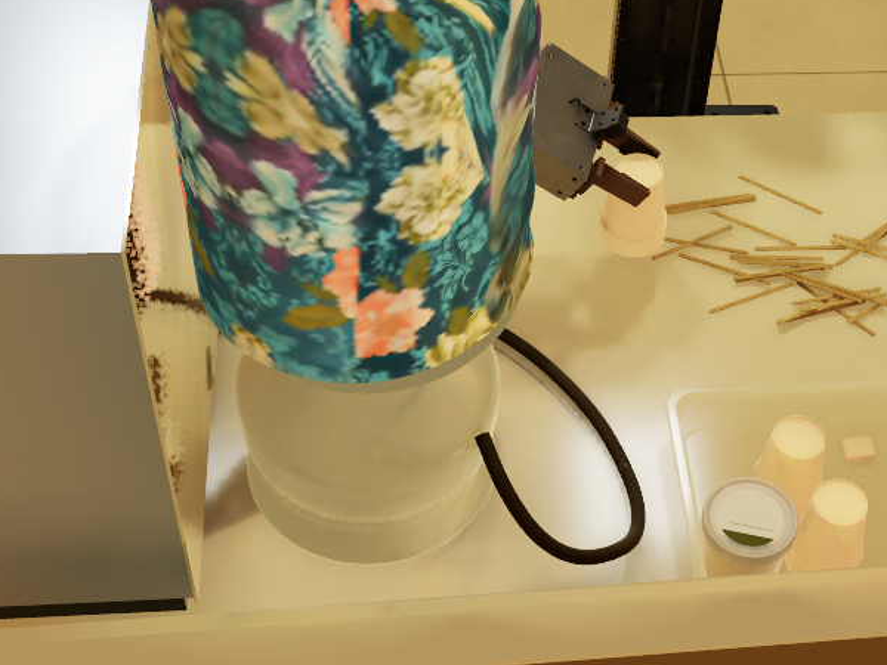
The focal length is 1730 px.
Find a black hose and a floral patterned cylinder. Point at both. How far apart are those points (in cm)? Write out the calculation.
Black hose: at (563, 553), depth ≈ 154.7 cm
Floral patterned cylinder: at (339, 138), depth ≈ 115.5 cm
Gap across the image ≈ 35.1 cm
Depth gap = 154.7 - 115.5 = 39.2 cm
Total distance = √(gap across the image² + depth gap²) = √(35.1² + 39.2²) = 52.6 cm
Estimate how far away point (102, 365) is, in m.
1.256
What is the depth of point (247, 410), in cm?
153.8
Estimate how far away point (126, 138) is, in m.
1.233
